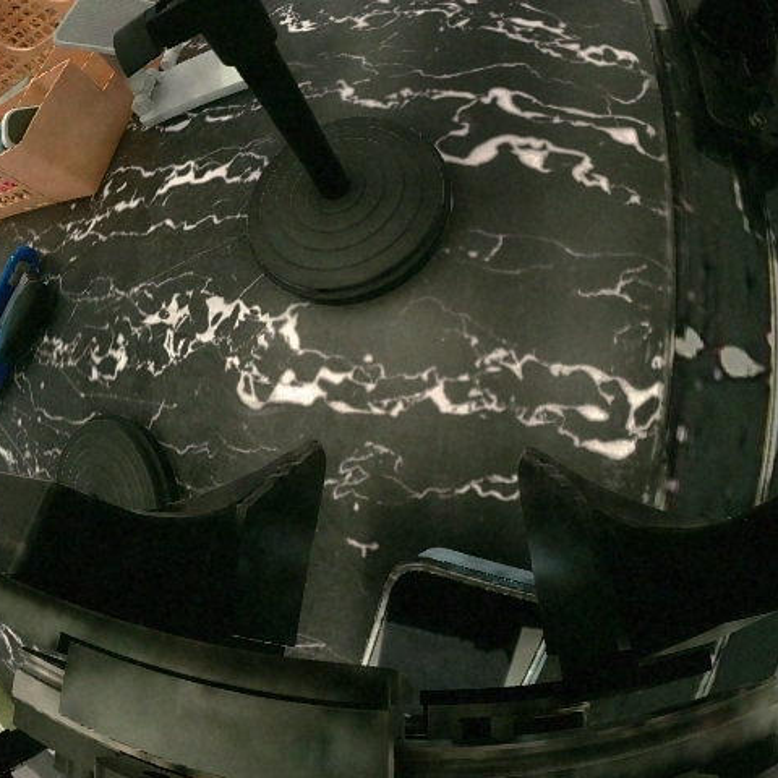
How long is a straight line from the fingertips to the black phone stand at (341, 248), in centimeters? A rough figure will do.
10
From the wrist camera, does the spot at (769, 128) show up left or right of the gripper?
right
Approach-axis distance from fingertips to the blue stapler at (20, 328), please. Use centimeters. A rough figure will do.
10
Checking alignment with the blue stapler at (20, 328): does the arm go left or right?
left
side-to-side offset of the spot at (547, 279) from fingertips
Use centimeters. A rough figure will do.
right 6
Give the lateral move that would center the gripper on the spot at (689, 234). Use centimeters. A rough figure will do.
right 15
